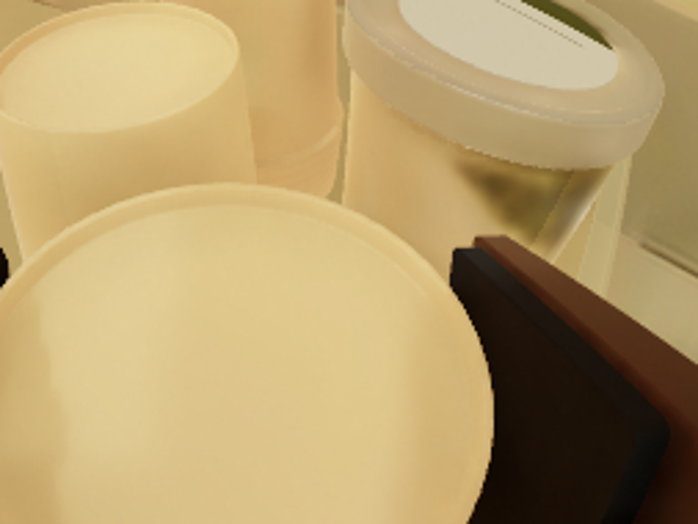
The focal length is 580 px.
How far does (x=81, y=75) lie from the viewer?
0.099 metres

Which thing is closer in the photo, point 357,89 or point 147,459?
point 147,459

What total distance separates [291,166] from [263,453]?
0.150 metres

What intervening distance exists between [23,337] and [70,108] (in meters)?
0.057

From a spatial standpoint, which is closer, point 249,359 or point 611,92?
point 249,359

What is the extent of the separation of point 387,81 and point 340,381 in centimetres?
8.9

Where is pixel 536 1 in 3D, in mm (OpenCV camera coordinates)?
(60, -76, 157)

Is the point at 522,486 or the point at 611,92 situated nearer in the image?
the point at 522,486

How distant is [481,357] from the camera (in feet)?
0.179

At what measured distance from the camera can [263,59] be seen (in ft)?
0.526

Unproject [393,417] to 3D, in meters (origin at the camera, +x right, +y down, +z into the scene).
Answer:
(0.004, 0.014, 0.052)

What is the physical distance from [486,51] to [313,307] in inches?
3.78

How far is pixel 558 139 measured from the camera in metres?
0.116

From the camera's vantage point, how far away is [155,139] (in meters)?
0.090

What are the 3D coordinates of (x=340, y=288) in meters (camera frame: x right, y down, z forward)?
(-0.001, 0.003, 0.062)

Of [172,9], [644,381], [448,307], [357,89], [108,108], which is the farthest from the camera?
[357,89]

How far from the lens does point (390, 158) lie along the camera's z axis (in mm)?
145

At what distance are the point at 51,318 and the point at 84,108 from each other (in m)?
0.054

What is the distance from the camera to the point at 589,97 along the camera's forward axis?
0.404 ft

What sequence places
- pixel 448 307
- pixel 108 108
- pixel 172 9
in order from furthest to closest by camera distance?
1. pixel 172 9
2. pixel 108 108
3. pixel 448 307

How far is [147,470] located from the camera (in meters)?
0.045

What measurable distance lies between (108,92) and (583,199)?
4.60 inches

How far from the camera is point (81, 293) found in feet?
0.184
